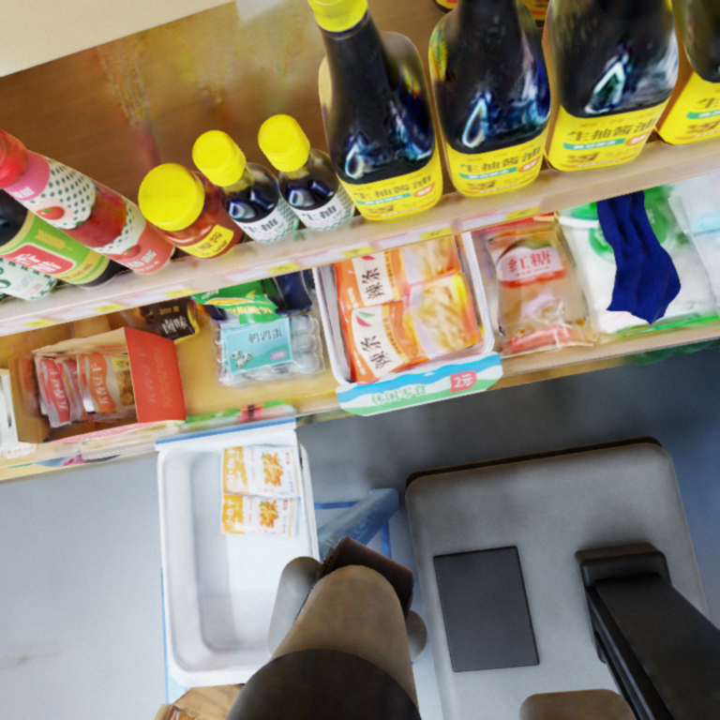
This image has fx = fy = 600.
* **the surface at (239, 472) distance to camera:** 0.91 meters
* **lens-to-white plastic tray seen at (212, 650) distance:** 0.87 meters
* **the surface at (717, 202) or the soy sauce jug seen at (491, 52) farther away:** The surface at (717, 202)
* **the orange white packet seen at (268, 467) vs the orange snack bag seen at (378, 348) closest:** The orange snack bag
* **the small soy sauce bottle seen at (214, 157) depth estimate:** 0.43 meters
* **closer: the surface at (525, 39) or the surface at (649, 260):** The surface at (525, 39)
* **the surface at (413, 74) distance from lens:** 0.42 meters
